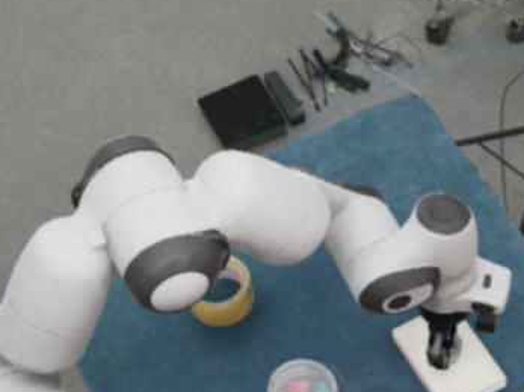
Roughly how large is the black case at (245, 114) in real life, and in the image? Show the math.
True size ≈ 15.6 cm
Edges: (211, 130), (274, 102)
Size in pixels = √((274 − 211)² + (130 − 102)²) = 69 px
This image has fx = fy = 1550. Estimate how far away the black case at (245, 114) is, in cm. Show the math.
Distance from the camera = focal length × true size ÷ size in pixels = 1550 × 15.6 ÷ 69 = 350.4 cm
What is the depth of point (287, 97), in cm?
349.6
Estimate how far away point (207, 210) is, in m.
1.713
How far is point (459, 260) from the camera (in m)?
1.983
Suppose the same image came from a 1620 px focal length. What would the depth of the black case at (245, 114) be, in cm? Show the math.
Distance from the camera = focal length × true size ÷ size in pixels = 1620 × 15.6 ÷ 69 = 366.3 cm
